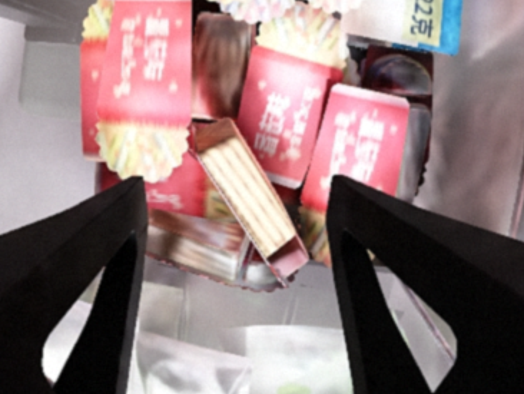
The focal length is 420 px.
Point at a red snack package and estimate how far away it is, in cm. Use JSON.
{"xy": [152, 62], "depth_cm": 23.5}
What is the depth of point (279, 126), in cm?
25.1
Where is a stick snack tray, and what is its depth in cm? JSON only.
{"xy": [246, 195], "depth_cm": 21.1}
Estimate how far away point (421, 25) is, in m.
0.225
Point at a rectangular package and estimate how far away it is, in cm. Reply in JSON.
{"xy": [417, 12], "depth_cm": 22.5}
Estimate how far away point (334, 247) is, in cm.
9.5
